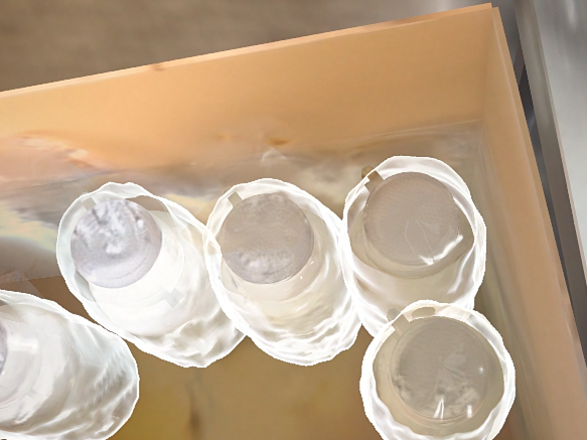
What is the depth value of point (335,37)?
62.7 cm

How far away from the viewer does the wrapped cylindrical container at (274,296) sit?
79.2 cm

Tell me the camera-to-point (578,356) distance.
55.1 cm

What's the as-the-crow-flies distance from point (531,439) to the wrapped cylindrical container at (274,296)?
29.3 cm

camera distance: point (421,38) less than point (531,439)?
Yes

